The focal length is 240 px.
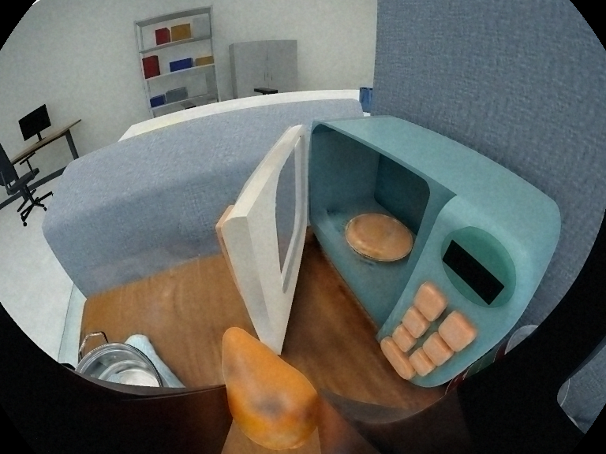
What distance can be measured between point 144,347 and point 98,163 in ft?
0.942

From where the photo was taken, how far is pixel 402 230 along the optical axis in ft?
0.807

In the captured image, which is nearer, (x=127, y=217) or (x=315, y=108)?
(x=127, y=217)

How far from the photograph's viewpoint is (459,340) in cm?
8.9

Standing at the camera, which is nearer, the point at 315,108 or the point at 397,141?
the point at 397,141

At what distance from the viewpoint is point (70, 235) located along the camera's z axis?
0.808 feet

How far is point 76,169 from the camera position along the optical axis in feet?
0.838

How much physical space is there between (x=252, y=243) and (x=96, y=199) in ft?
1.063

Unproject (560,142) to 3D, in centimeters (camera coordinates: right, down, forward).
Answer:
(18.1, -6.0, 9.2)

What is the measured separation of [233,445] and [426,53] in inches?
14.70

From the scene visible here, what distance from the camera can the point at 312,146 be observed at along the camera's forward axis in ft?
0.739

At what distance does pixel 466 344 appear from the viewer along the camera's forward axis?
0.085 m

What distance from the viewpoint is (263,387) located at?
0.068m

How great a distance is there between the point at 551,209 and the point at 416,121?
168mm

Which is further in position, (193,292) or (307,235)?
(307,235)

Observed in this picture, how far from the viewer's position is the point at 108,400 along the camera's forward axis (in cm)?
2.3

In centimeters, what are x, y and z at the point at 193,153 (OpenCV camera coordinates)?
(-15.6, -10.5, 31.0)
